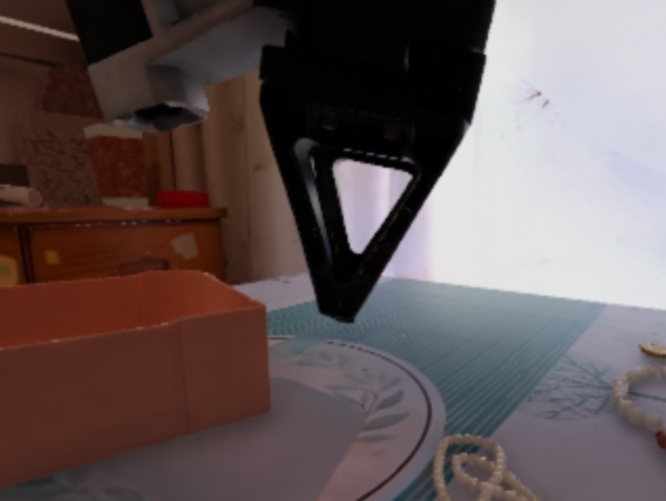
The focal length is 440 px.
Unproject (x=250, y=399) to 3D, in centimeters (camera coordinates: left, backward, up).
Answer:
(3.6, -20.1, -6.9)

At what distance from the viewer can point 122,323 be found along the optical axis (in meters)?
0.298

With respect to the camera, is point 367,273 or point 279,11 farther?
point 367,273

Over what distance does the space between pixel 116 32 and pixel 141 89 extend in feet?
0.070

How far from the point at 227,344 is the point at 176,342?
0.020m

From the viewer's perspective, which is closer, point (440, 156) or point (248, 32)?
point (440, 156)

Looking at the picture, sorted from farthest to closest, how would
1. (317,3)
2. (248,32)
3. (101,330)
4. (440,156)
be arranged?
1. (101,330)
2. (248,32)
3. (440,156)
4. (317,3)

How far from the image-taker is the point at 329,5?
4.70 inches

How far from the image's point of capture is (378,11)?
117 millimetres

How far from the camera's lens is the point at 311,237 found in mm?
160

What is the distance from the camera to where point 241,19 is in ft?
0.514

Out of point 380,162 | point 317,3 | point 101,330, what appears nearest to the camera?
point 317,3

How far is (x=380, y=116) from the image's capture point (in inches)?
5.17

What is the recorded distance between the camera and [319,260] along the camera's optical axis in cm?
16.0

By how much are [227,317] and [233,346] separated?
1.4 centimetres

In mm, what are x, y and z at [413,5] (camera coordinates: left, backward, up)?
(-22, -115, 61)

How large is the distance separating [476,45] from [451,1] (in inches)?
0.48

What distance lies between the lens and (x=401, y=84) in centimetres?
12.9

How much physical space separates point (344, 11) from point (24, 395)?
162mm

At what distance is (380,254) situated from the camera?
15.5 cm

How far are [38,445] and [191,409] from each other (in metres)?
0.051

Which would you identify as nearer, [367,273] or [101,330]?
[367,273]

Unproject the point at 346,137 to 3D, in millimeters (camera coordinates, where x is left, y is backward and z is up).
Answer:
(-6, -148, 36)
